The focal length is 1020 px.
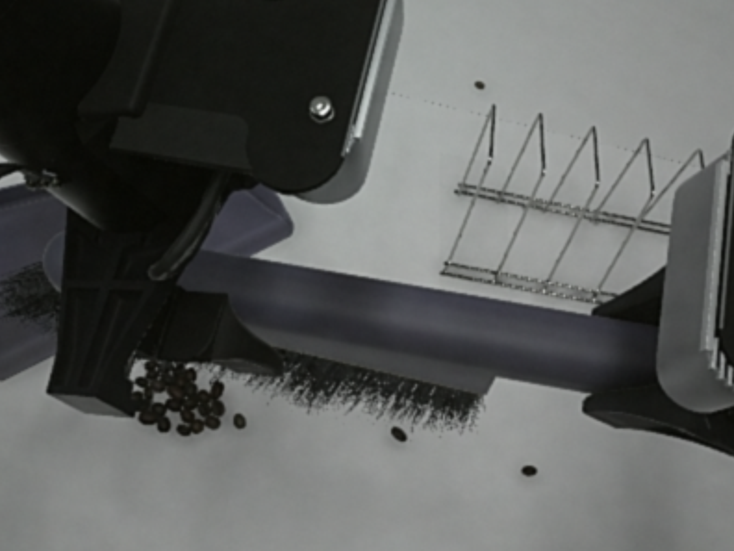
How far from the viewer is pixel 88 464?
1.894 feet

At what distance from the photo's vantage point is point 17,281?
461mm

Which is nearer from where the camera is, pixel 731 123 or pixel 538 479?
pixel 538 479

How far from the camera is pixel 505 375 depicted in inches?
16.06

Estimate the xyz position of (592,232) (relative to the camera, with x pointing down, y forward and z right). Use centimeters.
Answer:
(-3.3, 78.5, 17.2)

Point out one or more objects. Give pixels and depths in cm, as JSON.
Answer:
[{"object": "purple grey brush", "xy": [601, 349], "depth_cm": 39.4}]

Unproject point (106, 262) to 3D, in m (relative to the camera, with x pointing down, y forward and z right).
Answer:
(-0.004, 0.323, -0.082)

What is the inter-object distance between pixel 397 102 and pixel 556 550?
378 mm

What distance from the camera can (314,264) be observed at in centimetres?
70.3

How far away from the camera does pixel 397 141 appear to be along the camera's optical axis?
0.796m

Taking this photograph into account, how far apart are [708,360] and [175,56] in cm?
16.0

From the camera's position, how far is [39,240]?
0.654 m

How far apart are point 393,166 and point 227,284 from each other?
38.9 centimetres

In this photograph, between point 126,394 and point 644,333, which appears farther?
point 644,333

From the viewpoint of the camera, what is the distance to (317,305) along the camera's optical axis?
40.4 cm

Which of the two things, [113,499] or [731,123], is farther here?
[731,123]

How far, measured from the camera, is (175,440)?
599mm

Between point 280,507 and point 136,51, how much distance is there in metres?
0.374
